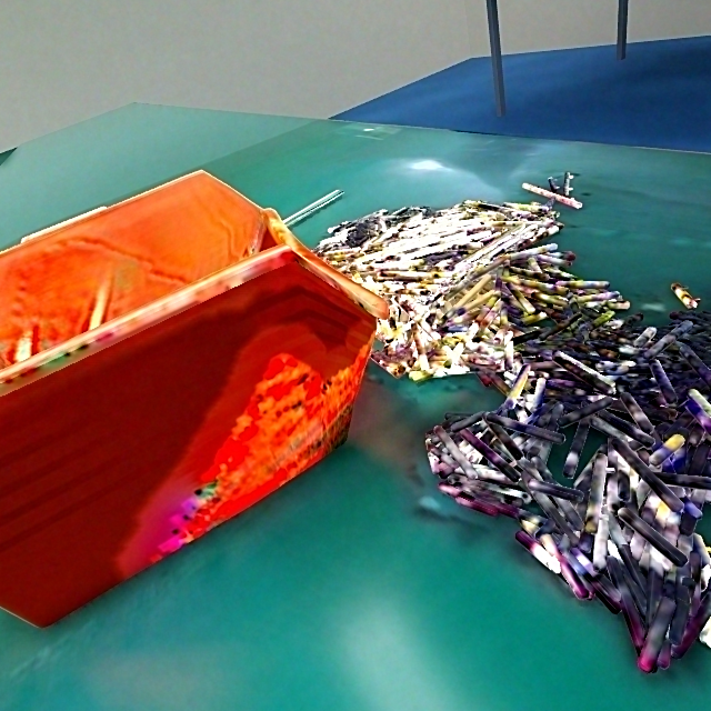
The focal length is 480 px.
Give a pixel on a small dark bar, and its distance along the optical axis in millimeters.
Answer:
(494,459), 113 millimeters

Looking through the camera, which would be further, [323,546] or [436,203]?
[436,203]

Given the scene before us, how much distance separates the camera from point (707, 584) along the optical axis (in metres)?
0.09

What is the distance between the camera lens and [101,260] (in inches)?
7.27

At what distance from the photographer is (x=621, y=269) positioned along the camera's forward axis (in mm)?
172

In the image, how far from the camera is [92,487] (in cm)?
10.8

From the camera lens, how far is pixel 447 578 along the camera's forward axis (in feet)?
0.34

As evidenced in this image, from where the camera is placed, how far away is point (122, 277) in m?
0.19

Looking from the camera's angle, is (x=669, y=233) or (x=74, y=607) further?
(x=669, y=233)

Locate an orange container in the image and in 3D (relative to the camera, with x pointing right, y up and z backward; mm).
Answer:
(172,399), at (-41, -10, -106)

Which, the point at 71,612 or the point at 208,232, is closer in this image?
the point at 71,612

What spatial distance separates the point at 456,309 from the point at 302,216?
169mm

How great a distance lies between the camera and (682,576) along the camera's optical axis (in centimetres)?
8.7

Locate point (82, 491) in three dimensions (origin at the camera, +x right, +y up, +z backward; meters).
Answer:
(-0.061, -0.030, -0.107)

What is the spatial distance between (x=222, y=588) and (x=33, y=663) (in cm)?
4.8

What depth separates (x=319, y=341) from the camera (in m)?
0.12

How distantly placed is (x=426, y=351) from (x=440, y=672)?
0.09 m

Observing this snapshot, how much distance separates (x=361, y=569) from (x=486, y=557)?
1.10 inches

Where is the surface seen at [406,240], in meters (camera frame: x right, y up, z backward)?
(0.023, 0.053, -0.221)
